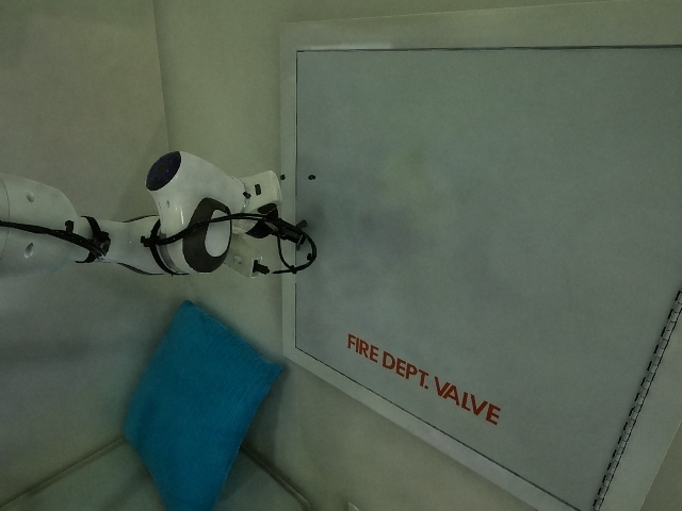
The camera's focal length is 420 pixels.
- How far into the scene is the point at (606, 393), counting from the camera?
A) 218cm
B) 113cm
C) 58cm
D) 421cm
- C
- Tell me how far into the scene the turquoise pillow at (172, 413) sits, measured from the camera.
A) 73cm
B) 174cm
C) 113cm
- C
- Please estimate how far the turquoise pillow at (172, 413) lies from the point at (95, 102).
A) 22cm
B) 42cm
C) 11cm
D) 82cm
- D
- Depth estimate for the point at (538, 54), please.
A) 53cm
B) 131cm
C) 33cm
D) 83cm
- A
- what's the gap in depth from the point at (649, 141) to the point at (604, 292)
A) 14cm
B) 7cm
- B
